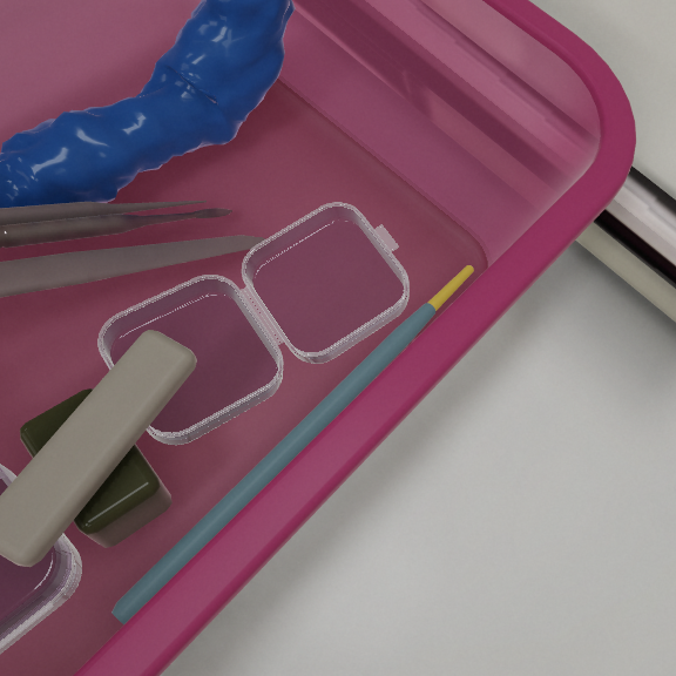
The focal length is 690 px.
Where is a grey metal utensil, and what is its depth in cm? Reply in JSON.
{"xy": [12, 282], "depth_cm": 14.0}
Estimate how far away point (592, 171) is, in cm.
13.6
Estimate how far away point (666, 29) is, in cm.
15.5
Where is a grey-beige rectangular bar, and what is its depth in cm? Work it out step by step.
Pixel: (63, 462)
Edge pixels: (61, 426), (114, 469)
Size in pixels = sqrt((114 - 61)^2 + (469 - 426)^2) = 68 px
Actual size ≈ 1.3 cm
Distance from the camera = focal length * actual size / size in pixels = 690 * 1.3 / 68 = 13.2 cm
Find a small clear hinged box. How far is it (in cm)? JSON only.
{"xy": [293, 275], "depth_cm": 18.2}
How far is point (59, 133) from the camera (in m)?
0.167
